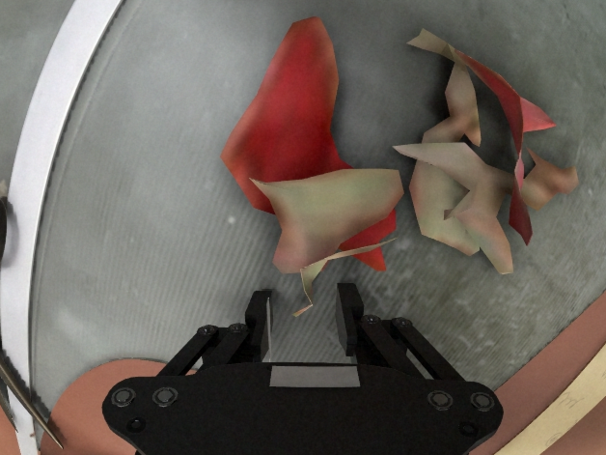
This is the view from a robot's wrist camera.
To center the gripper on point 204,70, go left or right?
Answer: left
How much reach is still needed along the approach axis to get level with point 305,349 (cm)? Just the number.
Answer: 0.7
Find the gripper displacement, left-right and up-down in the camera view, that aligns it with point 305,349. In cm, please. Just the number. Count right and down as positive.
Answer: [+0.0, +2.7]
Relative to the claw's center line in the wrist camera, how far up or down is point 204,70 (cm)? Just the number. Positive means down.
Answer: -9.2
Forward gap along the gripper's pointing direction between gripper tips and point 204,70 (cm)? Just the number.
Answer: 0.6
